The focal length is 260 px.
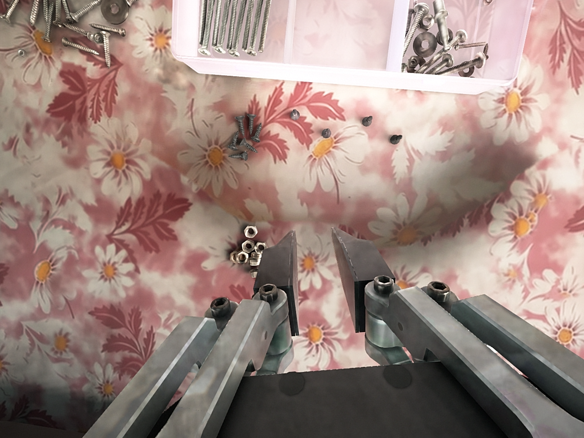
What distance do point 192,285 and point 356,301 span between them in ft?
0.66

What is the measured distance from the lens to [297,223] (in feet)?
0.76

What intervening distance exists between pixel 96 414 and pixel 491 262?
40.8 centimetres

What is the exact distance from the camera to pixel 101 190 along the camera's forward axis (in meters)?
0.23

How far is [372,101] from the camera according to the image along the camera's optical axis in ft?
0.71

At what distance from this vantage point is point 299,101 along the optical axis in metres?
0.22

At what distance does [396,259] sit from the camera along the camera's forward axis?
9.17 inches

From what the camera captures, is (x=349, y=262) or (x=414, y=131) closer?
(x=349, y=262)

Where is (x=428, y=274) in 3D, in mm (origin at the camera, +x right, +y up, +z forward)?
(123, -50, 234)

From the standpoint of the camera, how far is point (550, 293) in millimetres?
232

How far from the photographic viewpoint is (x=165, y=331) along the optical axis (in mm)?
249

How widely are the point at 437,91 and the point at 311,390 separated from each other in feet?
0.81

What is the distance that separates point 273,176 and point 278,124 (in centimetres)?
4.4

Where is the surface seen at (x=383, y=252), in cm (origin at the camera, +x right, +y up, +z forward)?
(8.2, -3.0, 23.3)

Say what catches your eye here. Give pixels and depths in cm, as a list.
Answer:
- bolt [238,28]: 20.6 cm

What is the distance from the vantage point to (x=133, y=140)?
22.8cm

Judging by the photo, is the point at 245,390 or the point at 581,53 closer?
the point at 245,390

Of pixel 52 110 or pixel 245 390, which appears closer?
pixel 245 390
